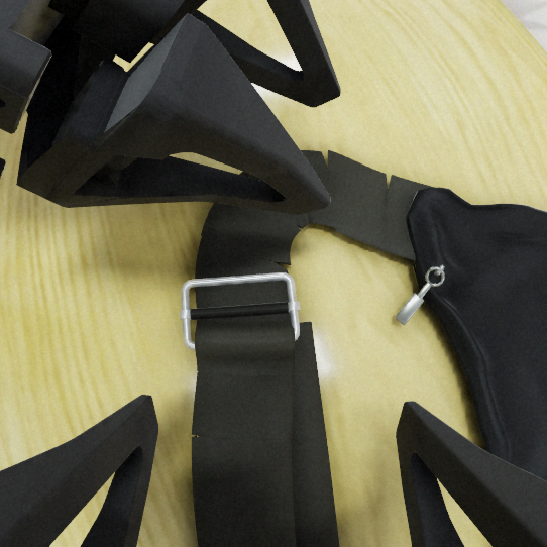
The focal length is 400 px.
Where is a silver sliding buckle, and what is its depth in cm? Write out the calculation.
Pixel: (289, 306)
Opposite edges: (179, 315), (299, 304)
Size in pixels = sqrt((299 - 179)^2 + (315 - 304)^2) = 121 px
Real size: about 4.6 cm
Distance from the camera = focal length * real size / size in pixels = 400 * 4.6 / 121 = 15.2 cm
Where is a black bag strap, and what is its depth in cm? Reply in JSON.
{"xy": [247, 428], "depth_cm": 13.6}
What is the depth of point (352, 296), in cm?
16.3
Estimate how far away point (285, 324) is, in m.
0.149
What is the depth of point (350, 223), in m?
0.166
